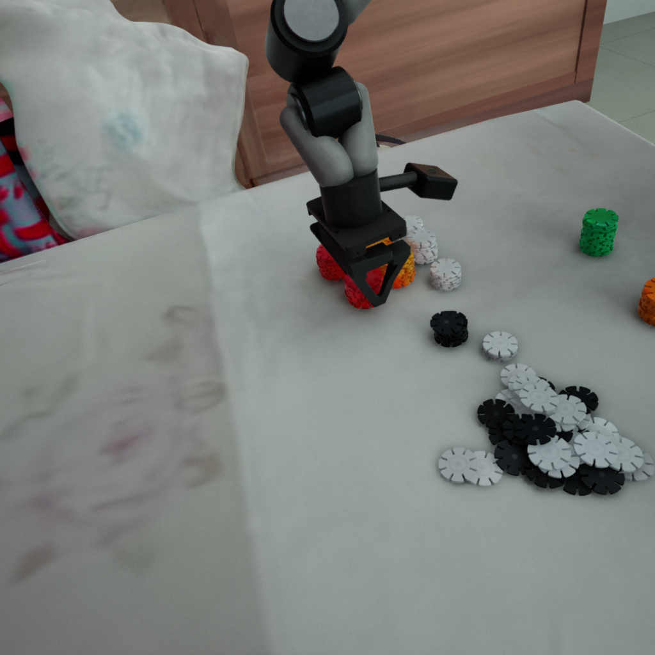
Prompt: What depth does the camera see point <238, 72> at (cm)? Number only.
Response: 77.8

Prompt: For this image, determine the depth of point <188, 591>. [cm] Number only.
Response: 40.8

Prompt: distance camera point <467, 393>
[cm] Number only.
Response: 49.7

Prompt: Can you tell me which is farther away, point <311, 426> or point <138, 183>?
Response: point <138, 183>

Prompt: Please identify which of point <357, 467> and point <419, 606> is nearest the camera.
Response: point <419, 606>

